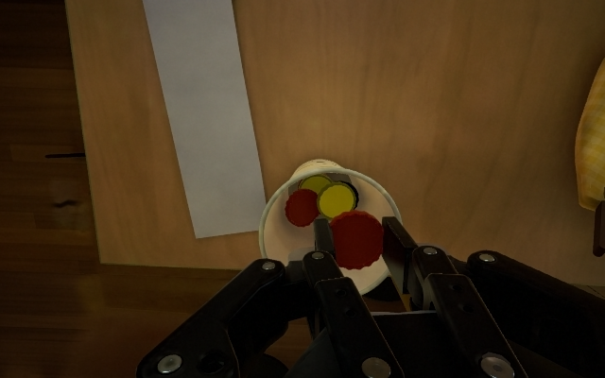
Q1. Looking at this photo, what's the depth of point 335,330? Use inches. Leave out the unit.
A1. 3.2

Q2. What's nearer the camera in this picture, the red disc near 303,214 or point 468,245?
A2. red disc near 303,214

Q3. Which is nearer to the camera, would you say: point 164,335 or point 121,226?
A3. point 121,226

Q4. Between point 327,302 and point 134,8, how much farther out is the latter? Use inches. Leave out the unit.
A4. 7.0

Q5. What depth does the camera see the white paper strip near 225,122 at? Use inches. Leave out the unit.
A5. 11.5

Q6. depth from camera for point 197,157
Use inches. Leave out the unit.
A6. 11.9

